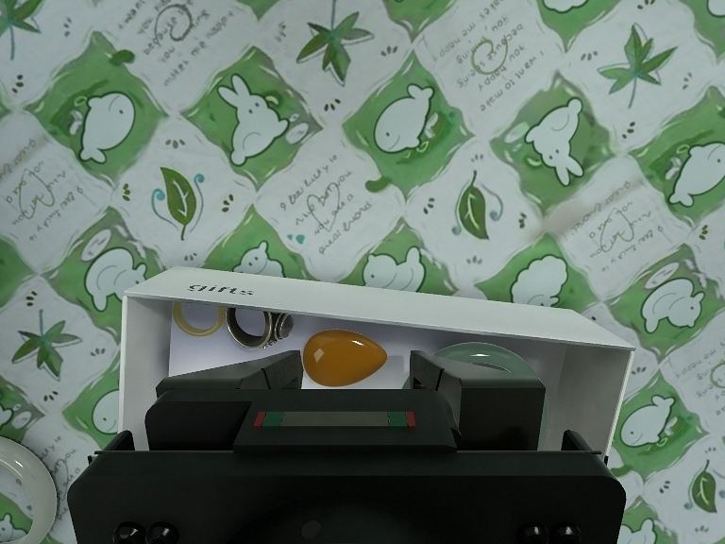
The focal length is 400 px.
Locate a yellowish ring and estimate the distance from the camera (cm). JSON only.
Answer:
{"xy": [179, 321], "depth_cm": 17.8}

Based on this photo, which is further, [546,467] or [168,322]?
[168,322]

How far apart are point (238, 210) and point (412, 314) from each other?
0.093m

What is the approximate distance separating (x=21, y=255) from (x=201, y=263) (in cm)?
8.1

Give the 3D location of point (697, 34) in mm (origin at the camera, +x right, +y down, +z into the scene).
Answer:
(146, -104, 176)

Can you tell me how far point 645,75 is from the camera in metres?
0.178

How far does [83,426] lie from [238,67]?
18.6 centimetres

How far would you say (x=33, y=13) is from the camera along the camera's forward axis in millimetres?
166

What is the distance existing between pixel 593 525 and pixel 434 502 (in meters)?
0.030

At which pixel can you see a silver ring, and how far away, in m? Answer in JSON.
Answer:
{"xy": [277, 331], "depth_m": 0.171}

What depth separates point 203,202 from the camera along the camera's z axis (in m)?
0.183

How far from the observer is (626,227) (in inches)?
7.49

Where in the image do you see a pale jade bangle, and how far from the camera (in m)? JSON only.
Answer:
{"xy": [17, 464], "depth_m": 0.189}

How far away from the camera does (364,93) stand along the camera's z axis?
17.6 centimetres

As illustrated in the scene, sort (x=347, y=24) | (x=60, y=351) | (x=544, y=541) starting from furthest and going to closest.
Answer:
1. (x=60, y=351)
2. (x=347, y=24)
3. (x=544, y=541)

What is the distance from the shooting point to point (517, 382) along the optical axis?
99 millimetres

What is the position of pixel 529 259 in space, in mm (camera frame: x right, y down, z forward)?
(80, -6, 193)

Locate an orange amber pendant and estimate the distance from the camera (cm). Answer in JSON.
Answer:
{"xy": [337, 367], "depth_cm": 18.0}

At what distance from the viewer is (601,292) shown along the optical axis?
196mm

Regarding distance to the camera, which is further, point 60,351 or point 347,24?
point 60,351

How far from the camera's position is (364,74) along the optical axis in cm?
17.5
